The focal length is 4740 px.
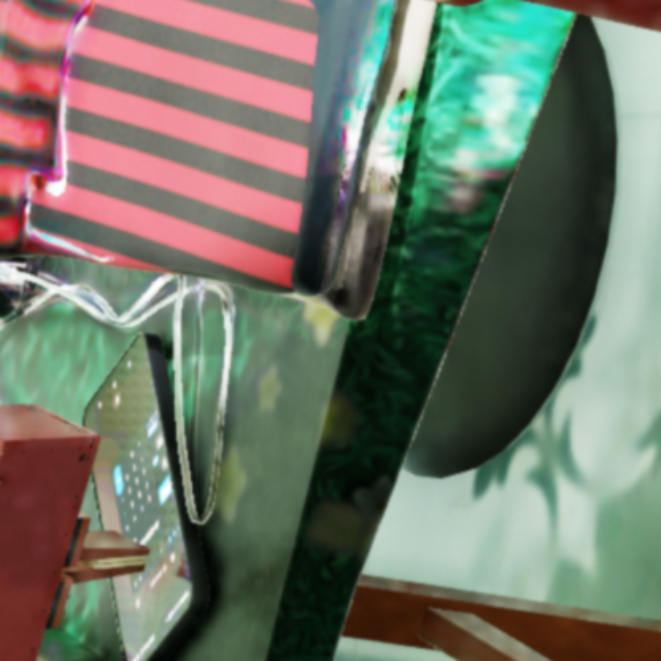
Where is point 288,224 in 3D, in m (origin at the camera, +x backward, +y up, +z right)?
(-2.153, 0.048, -0.019)

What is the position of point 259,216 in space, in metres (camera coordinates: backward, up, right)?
(-2.173, 0.052, -0.032)

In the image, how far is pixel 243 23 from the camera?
2.204 meters

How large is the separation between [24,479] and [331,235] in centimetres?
18.0

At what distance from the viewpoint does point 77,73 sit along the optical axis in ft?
7.518

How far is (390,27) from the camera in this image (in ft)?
6.970

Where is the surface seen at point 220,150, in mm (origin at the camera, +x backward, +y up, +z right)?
(-2207, 84, -51)

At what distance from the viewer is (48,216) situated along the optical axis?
7.564 ft

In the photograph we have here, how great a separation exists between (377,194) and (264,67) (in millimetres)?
84

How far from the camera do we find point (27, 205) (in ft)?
7.590

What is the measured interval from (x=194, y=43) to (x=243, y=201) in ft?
0.311

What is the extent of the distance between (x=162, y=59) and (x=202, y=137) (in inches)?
2.17

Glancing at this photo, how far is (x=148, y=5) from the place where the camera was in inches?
89.30

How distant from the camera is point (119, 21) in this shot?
227.9 cm

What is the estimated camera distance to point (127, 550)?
227.2 centimetres

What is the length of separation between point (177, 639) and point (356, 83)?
0.313 metres

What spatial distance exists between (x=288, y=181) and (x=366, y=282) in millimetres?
58

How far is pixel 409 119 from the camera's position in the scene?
2151 millimetres
